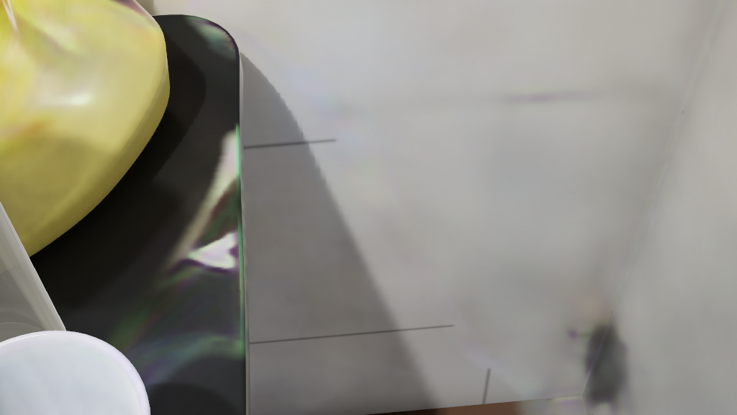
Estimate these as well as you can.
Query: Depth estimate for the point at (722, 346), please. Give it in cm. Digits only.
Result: 66.3
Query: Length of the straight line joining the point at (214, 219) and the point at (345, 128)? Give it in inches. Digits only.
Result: 9.1
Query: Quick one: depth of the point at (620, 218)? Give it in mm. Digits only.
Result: 804
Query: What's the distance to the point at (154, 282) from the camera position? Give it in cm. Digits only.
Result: 44.5
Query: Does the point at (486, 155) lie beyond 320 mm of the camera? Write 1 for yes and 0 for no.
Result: 1
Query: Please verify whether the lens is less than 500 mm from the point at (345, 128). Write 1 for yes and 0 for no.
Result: 0
